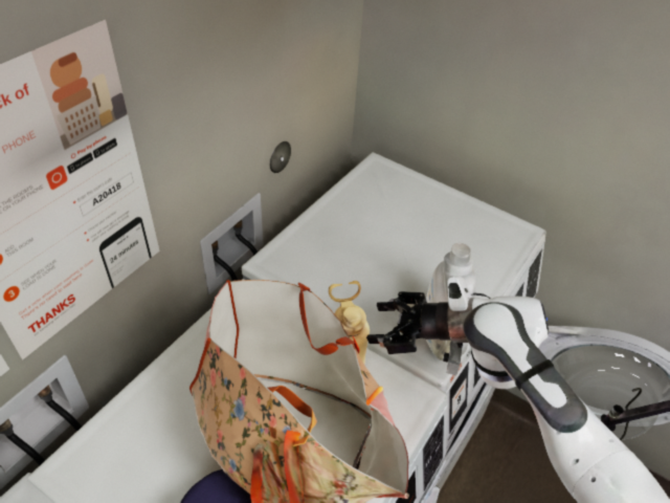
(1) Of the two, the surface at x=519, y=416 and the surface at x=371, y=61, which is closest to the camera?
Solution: The surface at x=371, y=61, it seems.
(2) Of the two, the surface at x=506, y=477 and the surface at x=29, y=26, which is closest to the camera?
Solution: The surface at x=29, y=26, it seems.
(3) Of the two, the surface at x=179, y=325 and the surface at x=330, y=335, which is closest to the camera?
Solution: The surface at x=330, y=335, it seems.
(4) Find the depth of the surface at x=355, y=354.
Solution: About 114 centimeters.
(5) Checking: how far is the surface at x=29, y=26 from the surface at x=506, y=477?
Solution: They're about 231 centimeters apart.
